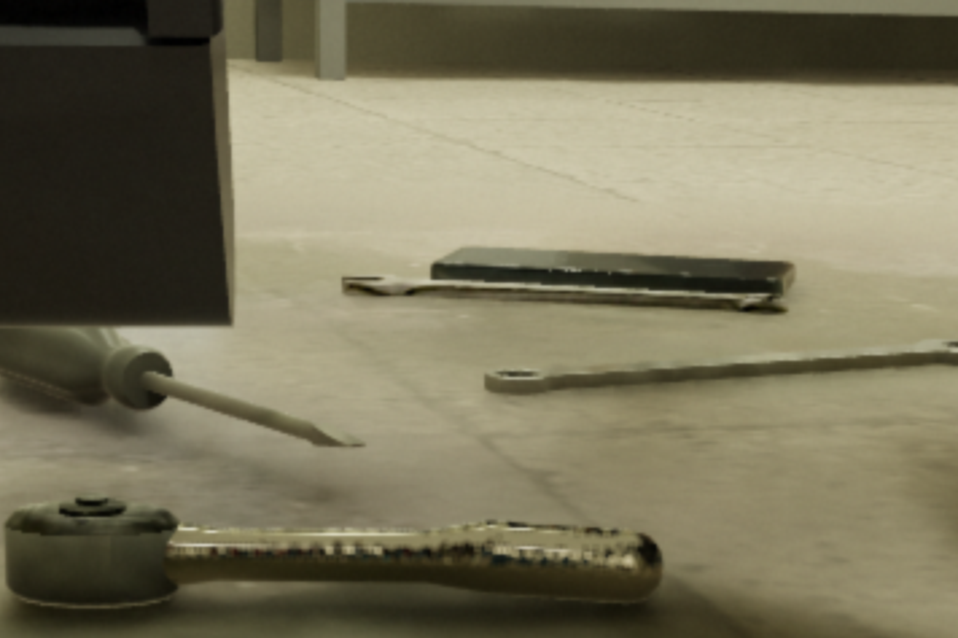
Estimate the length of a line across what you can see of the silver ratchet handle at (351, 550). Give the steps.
Physical span ≈ 15.5 cm
Opposite edges: (5, 550), (661, 550)
Span in pixels = 661 − 5 = 656 px
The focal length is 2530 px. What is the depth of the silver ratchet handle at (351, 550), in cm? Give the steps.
Depth = focal length × physical span ÷ span in pixels = 2530 × 15.5 ÷ 656 = 59.8 cm
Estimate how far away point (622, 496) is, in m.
0.74
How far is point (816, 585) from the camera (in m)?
0.64
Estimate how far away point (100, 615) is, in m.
0.60
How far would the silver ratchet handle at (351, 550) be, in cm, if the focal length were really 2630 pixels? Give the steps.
Depth = focal length × physical span ÷ span in pixels = 2630 × 15.5 ÷ 656 = 62.1 cm
